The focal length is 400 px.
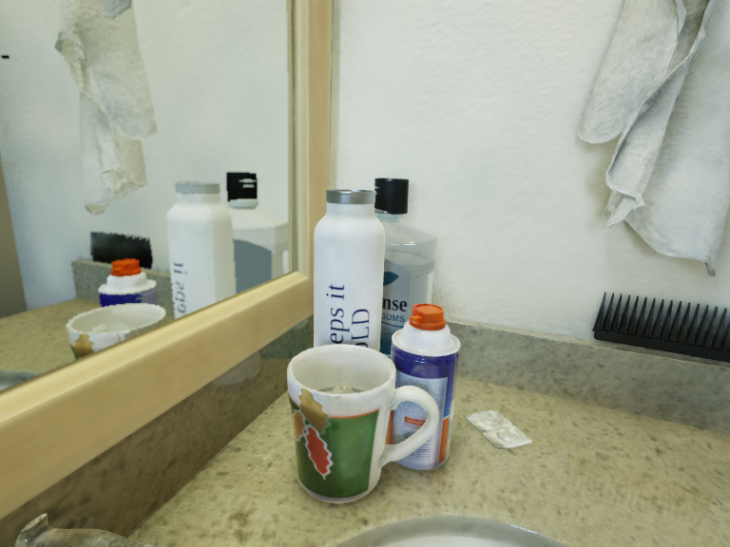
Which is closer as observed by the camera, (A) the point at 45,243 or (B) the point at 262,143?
(A) the point at 45,243

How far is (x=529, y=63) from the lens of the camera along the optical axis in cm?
46.3

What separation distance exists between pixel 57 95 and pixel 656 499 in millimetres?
546

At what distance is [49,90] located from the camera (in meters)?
0.229

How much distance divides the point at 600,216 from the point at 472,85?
0.216 metres

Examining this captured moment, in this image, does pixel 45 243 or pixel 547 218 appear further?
pixel 547 218

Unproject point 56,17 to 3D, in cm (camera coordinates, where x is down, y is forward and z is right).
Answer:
(-14.6, 22.8, -17.6)

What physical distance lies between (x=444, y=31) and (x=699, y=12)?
0.247m

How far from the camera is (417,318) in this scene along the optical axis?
0.354m

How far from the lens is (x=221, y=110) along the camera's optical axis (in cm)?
35.9

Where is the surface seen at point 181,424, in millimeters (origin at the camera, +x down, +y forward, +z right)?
(127, 336, -154)

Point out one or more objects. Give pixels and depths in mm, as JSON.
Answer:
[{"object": "black comb", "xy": [708, 345], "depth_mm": 450}, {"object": "white tall bottle", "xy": [348, 301], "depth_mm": 396}, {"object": "gray towel", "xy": [654, 178], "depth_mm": 410}, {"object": "mug", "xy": [342, 452], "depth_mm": 318}]

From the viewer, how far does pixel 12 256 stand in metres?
0.222

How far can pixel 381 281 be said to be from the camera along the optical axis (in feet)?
1.366

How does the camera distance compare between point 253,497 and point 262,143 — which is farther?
point 262,143

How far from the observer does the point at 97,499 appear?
27.1 centimetres

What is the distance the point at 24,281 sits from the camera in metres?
0.229

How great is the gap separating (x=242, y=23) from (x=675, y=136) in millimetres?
425
